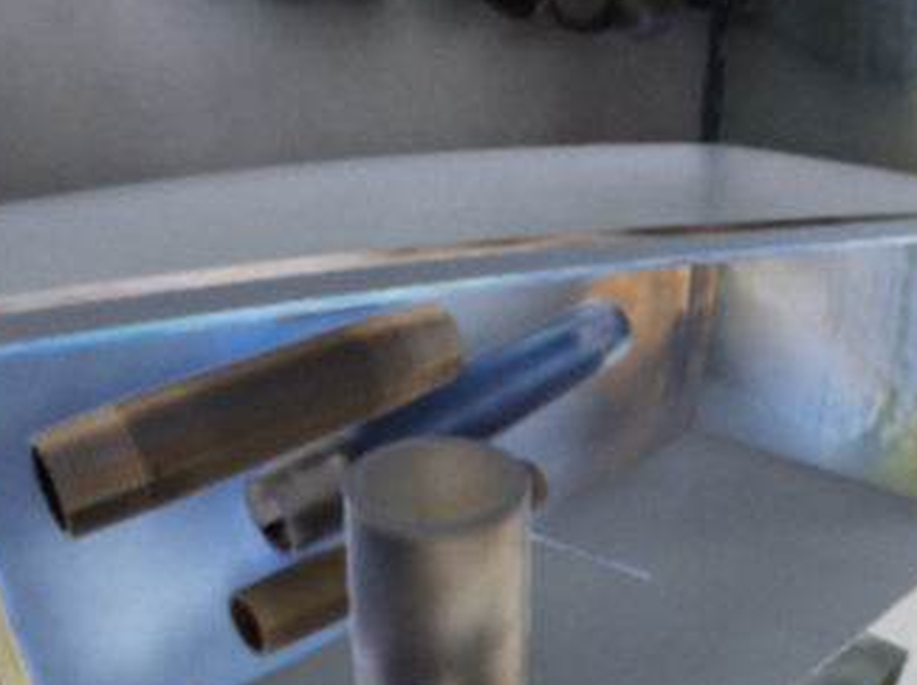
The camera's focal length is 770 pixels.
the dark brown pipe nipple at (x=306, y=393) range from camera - 15.4 cm.
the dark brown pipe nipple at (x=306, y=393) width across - 2.2 cm.
